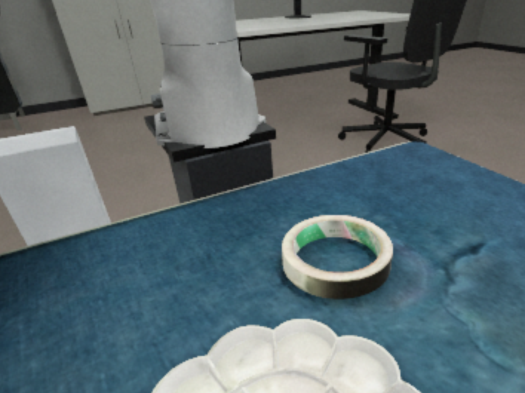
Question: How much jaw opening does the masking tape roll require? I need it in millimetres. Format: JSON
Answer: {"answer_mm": 92}

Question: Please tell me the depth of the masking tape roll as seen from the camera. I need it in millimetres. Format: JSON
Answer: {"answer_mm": 284}

